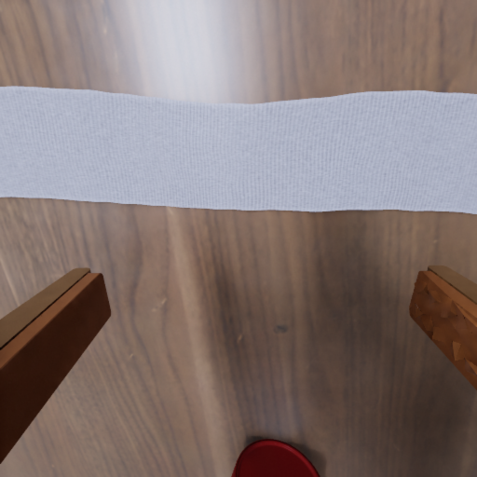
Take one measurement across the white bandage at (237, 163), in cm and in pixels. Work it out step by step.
True span ≈ 5.0 cm
Edge pixels: (237, 209), (239, 103)
Apparent span = √((239 − 237)² + (209 − 103)²) = 106 px
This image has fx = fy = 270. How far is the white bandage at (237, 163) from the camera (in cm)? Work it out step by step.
Distance = focal length × true span / apparent span = 270 × 5.0 / 106 = 12.7 cm
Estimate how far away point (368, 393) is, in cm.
17.8
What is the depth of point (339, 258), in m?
0.151
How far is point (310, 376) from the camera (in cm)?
17.6
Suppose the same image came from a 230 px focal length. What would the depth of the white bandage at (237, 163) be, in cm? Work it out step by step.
Distance = focal length × true span / apparent span = 230 × 5.0 / 106 = 10.8 cm
